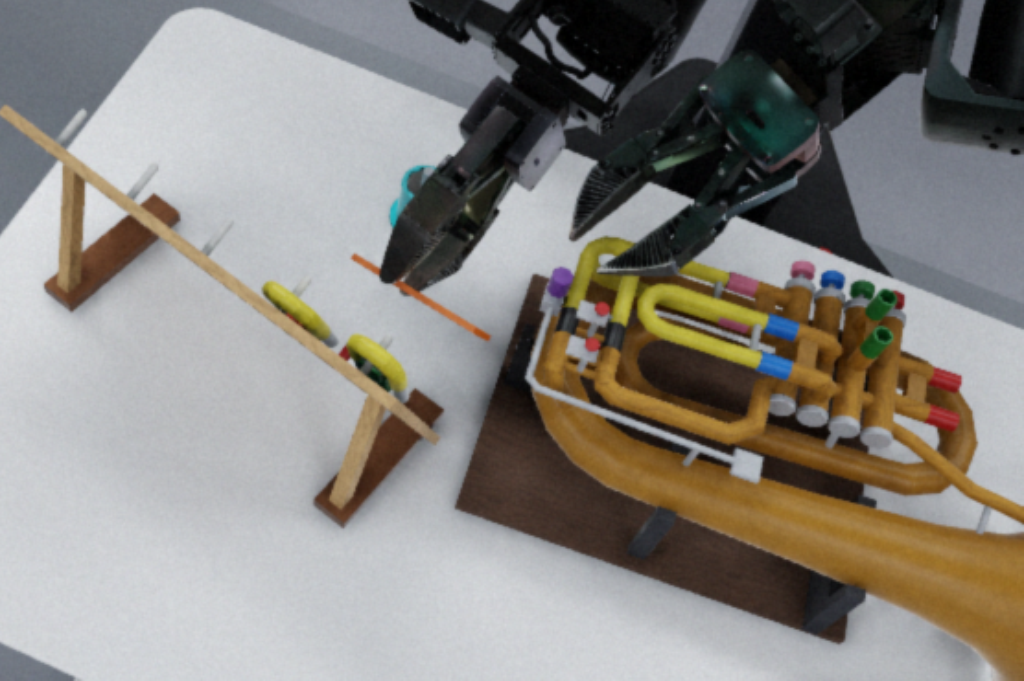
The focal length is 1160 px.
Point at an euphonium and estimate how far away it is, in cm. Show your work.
Pixel: (936, 586)
Endpoints: (753, 546), (882, 289)
Size in pixels = √((882 - 753)² + (546 - 289)²) = 288 px
Physical size ≈ 20.7 cm
Distance from the camera = focal length × physical size / size in pixels = 1160 × 20.7 / 288 = 83.4 cm
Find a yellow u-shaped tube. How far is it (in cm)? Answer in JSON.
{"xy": [297, 310], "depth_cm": 74.3}
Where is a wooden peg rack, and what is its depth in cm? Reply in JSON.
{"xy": [78, 280], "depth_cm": 93.9}
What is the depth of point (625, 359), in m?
0.875
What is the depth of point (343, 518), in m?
0.869
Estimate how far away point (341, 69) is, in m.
1.118
